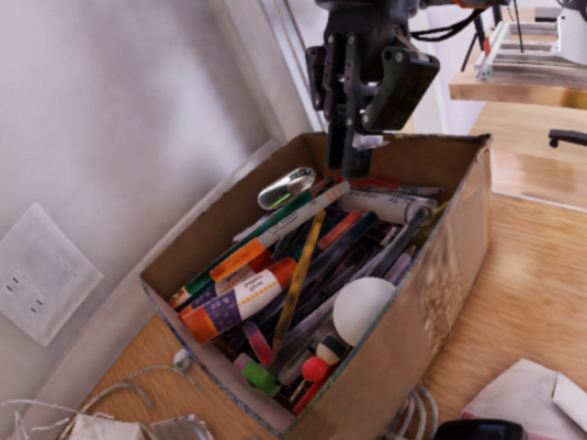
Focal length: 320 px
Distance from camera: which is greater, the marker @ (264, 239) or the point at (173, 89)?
the point at (173, 89)
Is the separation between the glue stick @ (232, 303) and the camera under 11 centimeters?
no
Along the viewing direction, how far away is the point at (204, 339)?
21.4 centimeters
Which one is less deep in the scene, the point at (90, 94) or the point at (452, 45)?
the point at (90, 94)
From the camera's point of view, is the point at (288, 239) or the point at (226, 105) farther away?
the point at (226, 105)
